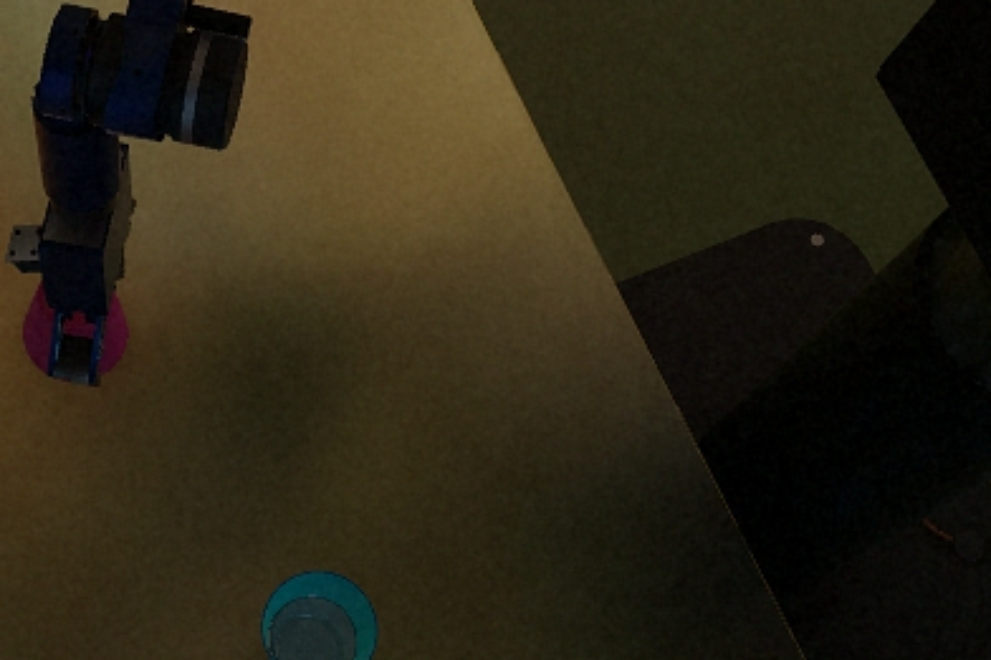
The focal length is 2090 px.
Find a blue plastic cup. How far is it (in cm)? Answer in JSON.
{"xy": [334, 628], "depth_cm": 143.3}
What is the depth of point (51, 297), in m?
1.311
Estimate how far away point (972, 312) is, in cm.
127.2
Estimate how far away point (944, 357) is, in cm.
131.0
